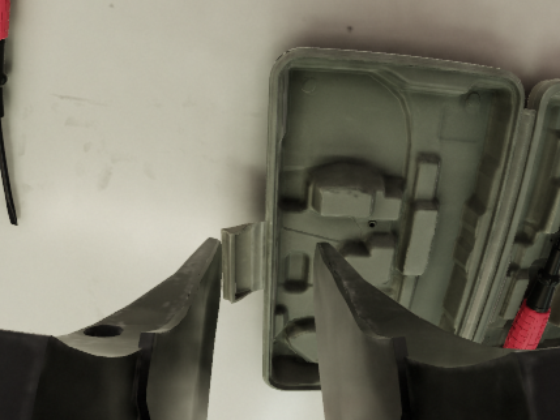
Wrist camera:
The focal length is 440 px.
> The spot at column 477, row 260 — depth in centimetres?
The spot at column 477, row 260 sits about 22.3 cm away.
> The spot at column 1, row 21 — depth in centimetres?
The spot at column 1, row 21 sits about 17.1 cm away.
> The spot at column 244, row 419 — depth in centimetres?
The spot at column 244, row 419 sits about 30.9 cm away.
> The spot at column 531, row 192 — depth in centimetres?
The spot at column 531, row 192 sits about 22.3 cm away.
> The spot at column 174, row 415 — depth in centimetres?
The spot at column 174, row 415 sits about 7.3 cm away.
